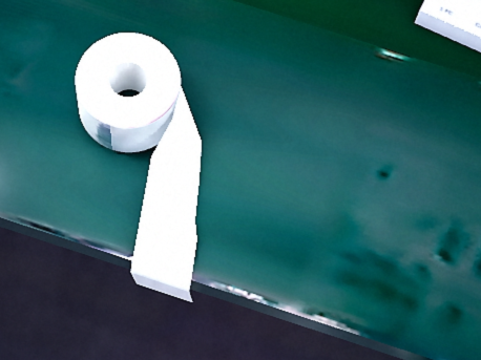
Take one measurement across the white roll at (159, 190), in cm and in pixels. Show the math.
True span ≈ 27.5 cm
Edges: (111, 34), (189, 288)
Span in pixels = √((189 - 111)² + (288 - 34)²) = 266 px
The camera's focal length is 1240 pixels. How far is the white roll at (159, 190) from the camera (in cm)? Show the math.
Depth = focal length × true span / span in pixels = 1240 × 27.5 / 266 = 128.2 cm
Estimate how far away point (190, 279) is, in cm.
128.2
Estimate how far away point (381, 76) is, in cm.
136.2
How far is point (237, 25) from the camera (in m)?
1.37
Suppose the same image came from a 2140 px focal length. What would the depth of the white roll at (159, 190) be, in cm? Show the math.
Depth = focal length × true span / span in pixels = 2140 × 27.5 / 266 = 221.2 cm
